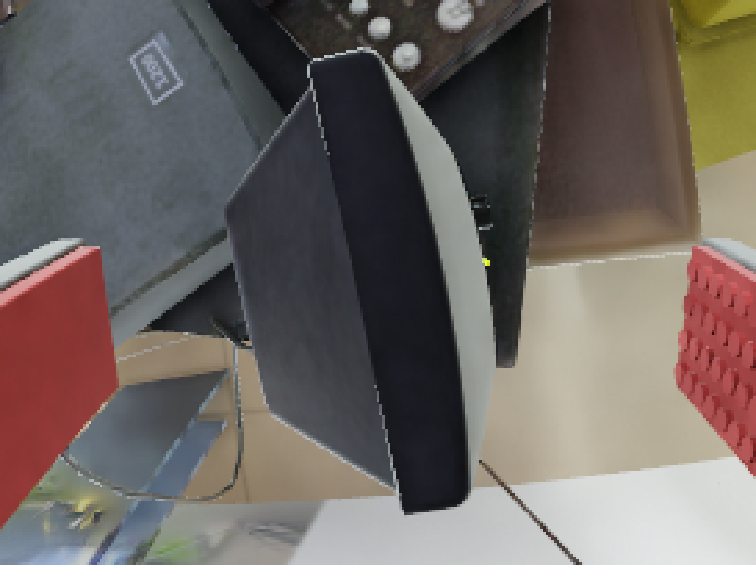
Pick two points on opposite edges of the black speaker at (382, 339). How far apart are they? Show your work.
Physical size ≈ 8.7 cm
Edges: (326, 58), (417, 514)
Size in pixels = √((417 − 326)² + (514 − 58)²) = 465 px
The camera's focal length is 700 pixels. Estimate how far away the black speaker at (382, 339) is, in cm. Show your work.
Distance from the camera = focal length × physical size / size in pixels = 700 × 8.7 / 465 = 13.1 cm
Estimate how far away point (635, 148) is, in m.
0.42
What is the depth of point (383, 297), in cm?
12.6
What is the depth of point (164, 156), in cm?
25.6
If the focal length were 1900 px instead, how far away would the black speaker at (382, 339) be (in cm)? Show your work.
Distance from the camera = focal length × physical size / size in pixels = 1900 × 8.7 / 465 = 35.5 cm
